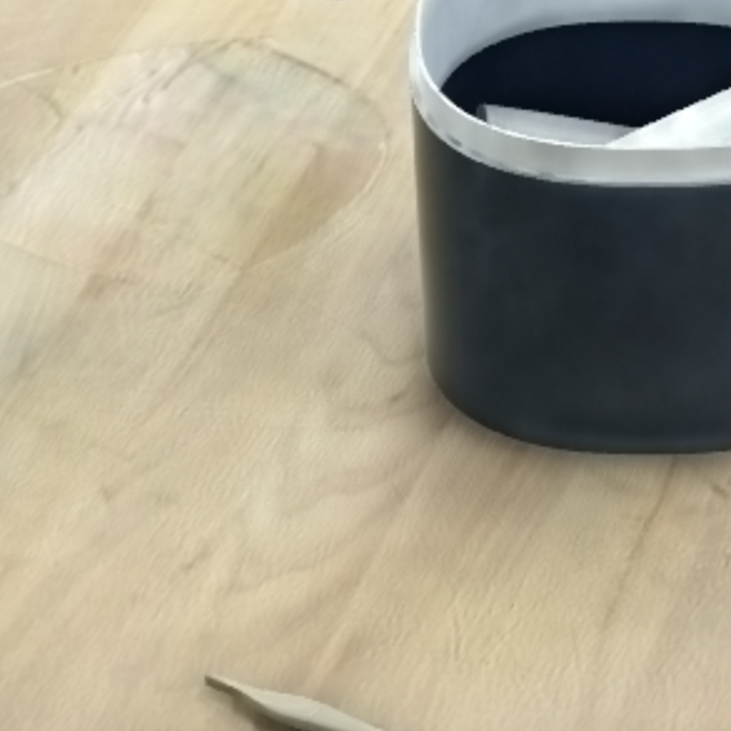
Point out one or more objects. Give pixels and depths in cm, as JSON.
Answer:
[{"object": "dark round container", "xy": [550, 305], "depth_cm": 107.5}]

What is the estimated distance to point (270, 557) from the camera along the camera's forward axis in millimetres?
1075

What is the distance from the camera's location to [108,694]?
3.389ft

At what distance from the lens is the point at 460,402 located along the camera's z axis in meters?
1.119

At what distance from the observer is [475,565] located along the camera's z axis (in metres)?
1.069

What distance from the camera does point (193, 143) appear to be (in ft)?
4.067

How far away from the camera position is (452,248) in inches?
42.74

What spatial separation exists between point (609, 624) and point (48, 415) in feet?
0.613

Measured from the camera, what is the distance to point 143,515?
3.583 feet

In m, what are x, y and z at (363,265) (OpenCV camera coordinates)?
(-0.001, -0.030, 1.183)

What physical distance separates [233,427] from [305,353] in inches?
1.58

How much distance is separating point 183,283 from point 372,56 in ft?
0.446

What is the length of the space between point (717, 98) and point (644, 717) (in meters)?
0.207

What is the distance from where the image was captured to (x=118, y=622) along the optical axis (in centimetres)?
105.6

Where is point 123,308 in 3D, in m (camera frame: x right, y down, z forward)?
(-0.073, -0.017, 1.171)
